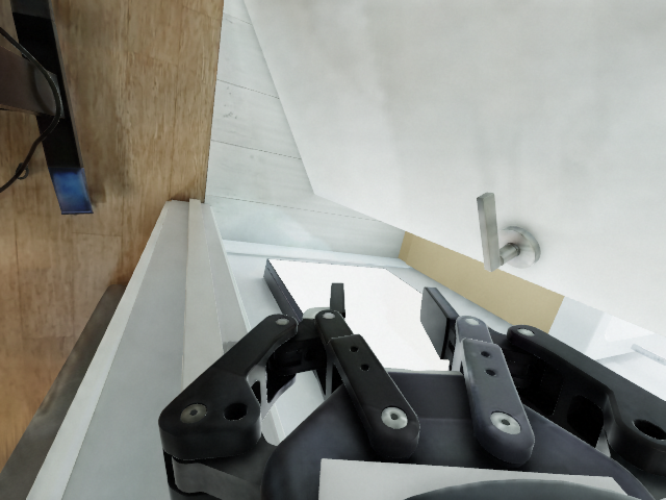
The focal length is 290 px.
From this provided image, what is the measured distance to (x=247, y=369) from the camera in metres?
0.09

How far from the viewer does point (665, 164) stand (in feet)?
0.87

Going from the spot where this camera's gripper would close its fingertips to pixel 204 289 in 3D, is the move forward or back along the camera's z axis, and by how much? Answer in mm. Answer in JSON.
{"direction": "forward", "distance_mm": 251}

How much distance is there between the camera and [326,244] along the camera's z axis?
1.41 meters

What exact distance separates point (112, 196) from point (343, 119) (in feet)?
2.72

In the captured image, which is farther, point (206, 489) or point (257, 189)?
point (257, 189)

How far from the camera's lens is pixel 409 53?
463 mm

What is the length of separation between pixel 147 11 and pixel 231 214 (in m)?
0.66

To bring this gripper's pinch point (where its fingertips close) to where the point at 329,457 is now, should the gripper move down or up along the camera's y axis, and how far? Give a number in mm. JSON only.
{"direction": "down", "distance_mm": 17}

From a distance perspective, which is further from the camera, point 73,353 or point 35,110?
point 73,353

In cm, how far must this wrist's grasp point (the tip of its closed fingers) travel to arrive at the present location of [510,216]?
36.6

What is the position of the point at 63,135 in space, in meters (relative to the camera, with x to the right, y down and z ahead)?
(-0.727, -0.308, 0.795)

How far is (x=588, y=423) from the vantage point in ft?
0.32

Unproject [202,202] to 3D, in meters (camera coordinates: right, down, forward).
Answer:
(-0.498, -0.180, 1.122)

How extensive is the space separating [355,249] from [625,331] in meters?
1.03

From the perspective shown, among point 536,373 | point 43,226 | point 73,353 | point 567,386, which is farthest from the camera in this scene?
point 43,226

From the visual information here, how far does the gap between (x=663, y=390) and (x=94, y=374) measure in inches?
55.04

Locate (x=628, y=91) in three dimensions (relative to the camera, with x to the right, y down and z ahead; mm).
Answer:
(265, -143, 264)

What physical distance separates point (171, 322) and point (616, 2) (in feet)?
1.74

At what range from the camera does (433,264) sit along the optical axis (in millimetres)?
1367

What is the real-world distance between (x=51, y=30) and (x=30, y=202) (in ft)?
1.64

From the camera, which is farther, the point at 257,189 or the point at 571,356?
the point at 257,189

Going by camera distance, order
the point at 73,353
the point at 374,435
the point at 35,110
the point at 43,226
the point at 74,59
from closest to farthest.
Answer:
the point at 374,435 < the point at 35,110 < the point at 73,353 < the point at 74,59 < the point at 43,226

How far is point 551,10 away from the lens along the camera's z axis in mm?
286

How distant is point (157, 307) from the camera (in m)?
0.37

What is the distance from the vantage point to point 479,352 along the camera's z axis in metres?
0.09

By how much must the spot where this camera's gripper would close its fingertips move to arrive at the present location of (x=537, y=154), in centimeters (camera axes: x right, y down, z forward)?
(22.3, -14.6, 19.1)
